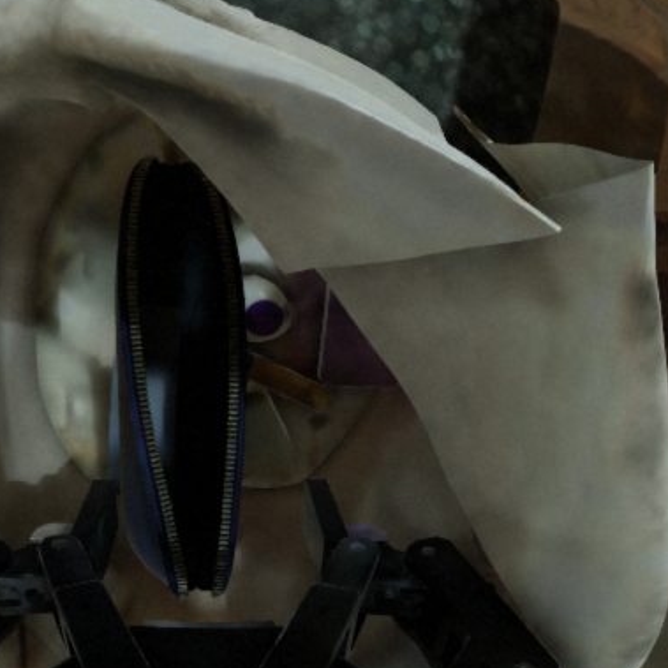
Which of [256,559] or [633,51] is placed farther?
[633,51]

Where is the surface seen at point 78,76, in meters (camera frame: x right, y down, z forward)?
(-0.039, -0.040, 0.067)

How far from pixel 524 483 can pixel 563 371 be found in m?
0.026

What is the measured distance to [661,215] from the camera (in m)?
0.450

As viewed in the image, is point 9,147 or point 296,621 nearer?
point 296,621

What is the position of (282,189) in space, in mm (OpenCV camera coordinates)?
(-8, -22, 77)

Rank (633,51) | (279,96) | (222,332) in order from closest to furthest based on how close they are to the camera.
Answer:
(279,96), (222,332), (633,51)

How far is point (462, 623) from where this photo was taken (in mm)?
107

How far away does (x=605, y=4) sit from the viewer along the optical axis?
767mm

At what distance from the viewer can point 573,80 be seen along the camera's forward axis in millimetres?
791

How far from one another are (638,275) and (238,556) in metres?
0.291

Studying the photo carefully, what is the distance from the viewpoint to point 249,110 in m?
0.056

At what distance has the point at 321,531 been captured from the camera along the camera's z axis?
0.145m

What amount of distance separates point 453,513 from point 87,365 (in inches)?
9.01

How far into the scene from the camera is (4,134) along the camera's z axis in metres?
0.139

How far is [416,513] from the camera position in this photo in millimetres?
193
